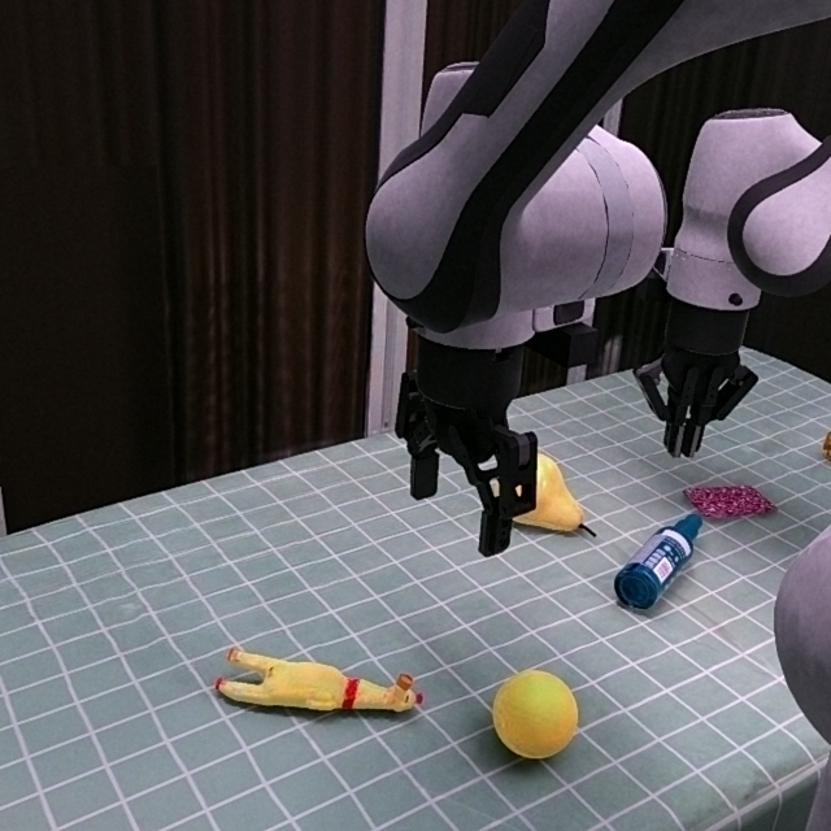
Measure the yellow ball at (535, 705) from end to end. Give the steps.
Real size ≈ 6.2 cm
Opposite edges: (535, 669), (535, 757)
Apparent size = 757 - 669 = 88 px
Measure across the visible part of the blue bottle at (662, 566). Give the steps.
Real size ≈ 4.2 cm
Opposite edges: (640, 548), (675, 577)
Apparent size = √((675 - 640)² + (577 - 548)²) = 45 px
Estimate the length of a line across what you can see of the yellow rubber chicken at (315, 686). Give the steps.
Real size ≈ 3.4 cm
Opposite edges: (313, 708), (319, 663)
Apparent size = √((319 - 313)² + (708 - 663)²) = 45 px
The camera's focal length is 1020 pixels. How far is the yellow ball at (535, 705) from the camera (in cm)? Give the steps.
Depth = focal length × real size / apparent size = 1020 × 6.2 / 88 = 71.9 cm
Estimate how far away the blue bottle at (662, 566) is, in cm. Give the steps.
Depth = focal length × real size / apparent size = 1020 × 4.2 / 45 = 95.2 cm
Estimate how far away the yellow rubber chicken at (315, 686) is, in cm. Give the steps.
Depth = focal length × real size / apparent size = 1020 × 3.4 / 45 = 77.1 cm
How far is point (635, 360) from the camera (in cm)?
170.6
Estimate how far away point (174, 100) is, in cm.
108.6
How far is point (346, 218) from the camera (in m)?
1.22
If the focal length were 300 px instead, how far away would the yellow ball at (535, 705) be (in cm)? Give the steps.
Depth = focal length × real size / apparent size = 300 × 6.2 / 88 = 21.1 cm
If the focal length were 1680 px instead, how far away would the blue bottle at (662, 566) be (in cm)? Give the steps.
Depth = focal length × real size / apparent size = 1680 × 4.2 / 45 = 156.8 cm
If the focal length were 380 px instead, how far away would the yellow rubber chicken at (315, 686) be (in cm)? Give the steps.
Depth = focal length × real size / apparent size = 380 × 3.4 / 45 = 28.7 cm
